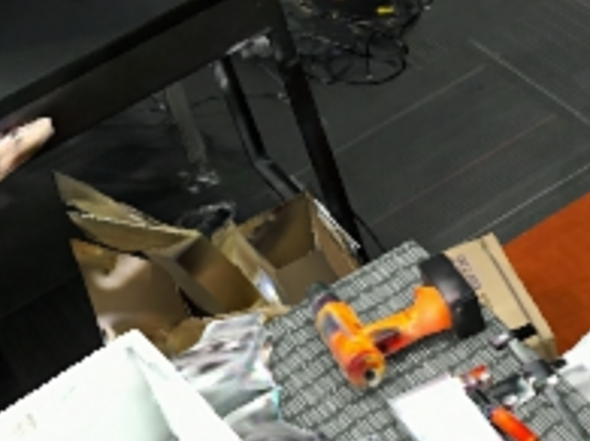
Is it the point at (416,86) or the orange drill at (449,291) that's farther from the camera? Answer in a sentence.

That's the point at (416,86).

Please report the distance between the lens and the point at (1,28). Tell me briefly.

Estimated at 2.74 m.

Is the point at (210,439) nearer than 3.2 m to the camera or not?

Yes.

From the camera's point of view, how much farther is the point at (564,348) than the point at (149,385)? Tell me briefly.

0.78 m behind.

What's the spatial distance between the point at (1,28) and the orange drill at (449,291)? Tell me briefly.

Just about 1.04 m.

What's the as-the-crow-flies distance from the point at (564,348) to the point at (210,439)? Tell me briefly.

approx 1.11 m

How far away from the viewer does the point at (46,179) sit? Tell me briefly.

About 3.68 m from the camera.

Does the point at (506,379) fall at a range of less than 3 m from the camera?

Yes.

